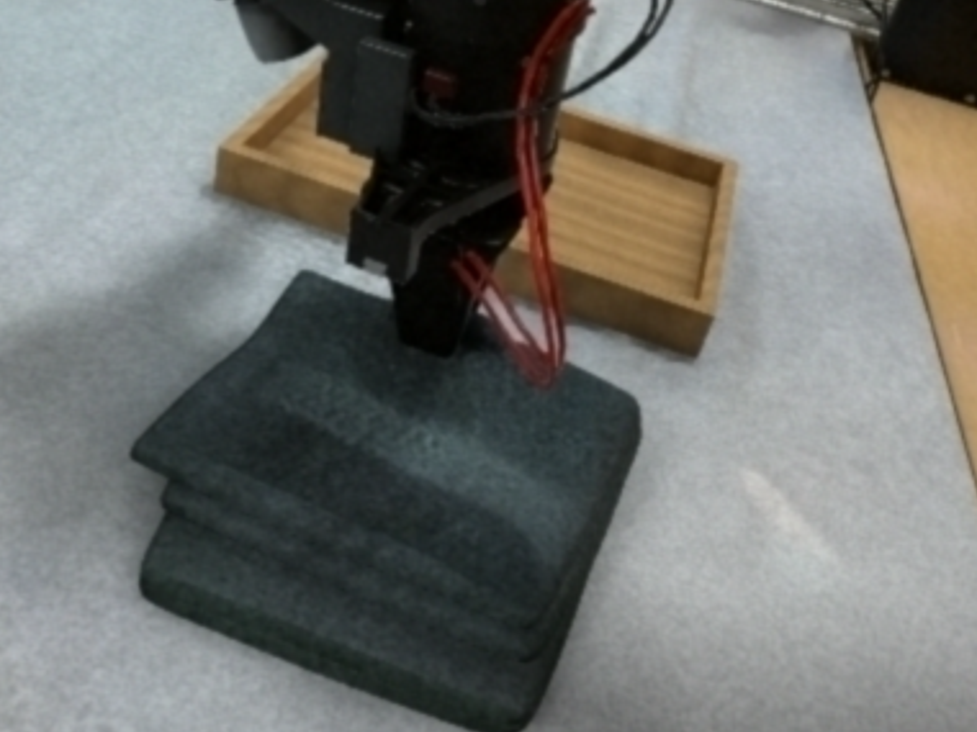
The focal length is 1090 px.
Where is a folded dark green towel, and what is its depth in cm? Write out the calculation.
Location: (466, 496)
Edge pixels: (170, 408), (593, 566)
Size in pixels = √((593 − 170)² + (566 − 408)²) = 452 px
Real size ≈ 15.5 cm
Distance = focal length × real size ÷ size in pixels = 1090 × 15.5 ÷ 452 = 37.4 cm
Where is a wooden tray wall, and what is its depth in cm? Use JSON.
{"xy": [605, 301], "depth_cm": 49.2}
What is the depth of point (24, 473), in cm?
36.2
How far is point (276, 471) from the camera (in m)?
0.365
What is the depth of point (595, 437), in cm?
40.2
